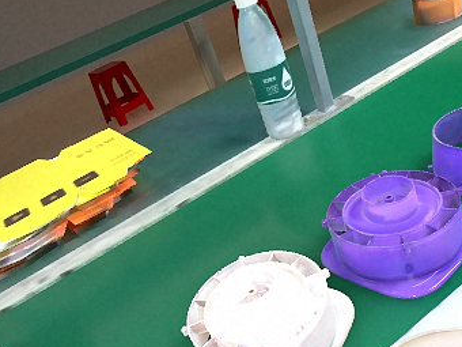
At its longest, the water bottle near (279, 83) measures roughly 0.206 metres.
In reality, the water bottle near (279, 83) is 0.063 metres wide.
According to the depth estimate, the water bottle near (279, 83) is 0.705 metres from the camera.
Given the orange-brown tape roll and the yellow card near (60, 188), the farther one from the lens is the orange-brown tape roll.
